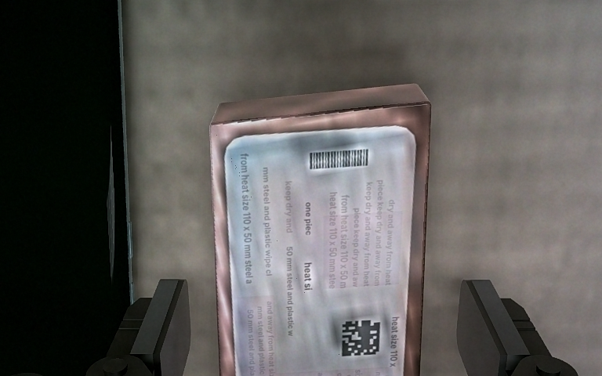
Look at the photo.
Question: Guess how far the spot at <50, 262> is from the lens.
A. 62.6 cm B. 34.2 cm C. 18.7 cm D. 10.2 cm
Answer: C. 18.7 cm

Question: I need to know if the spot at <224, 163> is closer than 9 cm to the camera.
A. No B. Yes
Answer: A. No

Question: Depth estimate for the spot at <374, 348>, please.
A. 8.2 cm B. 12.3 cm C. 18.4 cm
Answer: C. 18.4 cm

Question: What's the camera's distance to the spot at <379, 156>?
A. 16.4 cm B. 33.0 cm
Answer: A. 16.4 cm

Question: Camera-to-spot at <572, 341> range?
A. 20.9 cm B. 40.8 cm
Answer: A. 20.9 cm

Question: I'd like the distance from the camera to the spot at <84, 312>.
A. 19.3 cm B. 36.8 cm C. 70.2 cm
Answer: A. 19.3 cm

